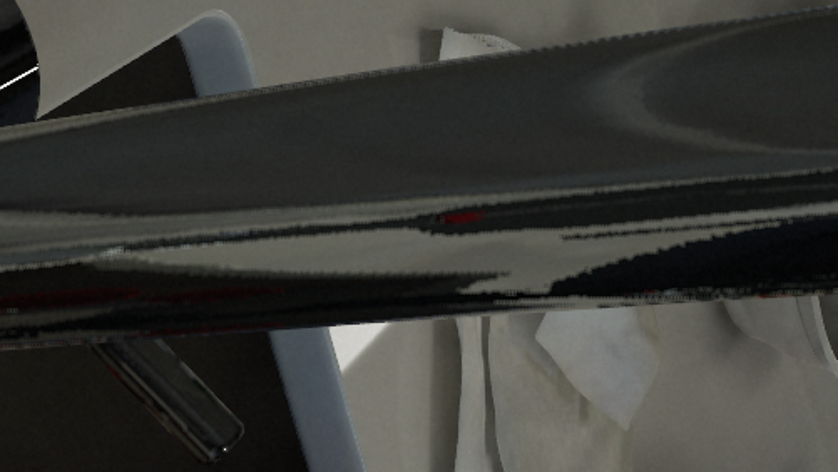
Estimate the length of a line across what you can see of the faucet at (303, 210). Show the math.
True span ≈ 2.2 cm
Edges: (295, 82), (312, 328)
Span in pixels = √((312 − 295)² + (328 − 82)²) = 247 px
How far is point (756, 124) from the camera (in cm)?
13.5
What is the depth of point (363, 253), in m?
0.153
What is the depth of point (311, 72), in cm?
52.9
